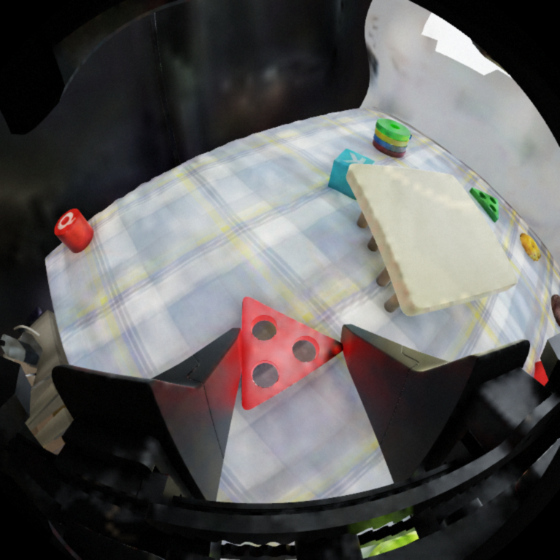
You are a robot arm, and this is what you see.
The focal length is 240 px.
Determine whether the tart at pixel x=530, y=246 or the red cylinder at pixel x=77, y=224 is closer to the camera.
the red cylinder
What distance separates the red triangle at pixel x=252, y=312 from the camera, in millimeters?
113 millimeters
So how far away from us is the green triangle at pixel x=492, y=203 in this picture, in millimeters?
213 millimeters
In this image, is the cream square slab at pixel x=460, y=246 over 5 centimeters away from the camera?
yes
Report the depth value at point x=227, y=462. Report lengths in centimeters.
10.4 centimeters
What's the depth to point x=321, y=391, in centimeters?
12.5 centimeters
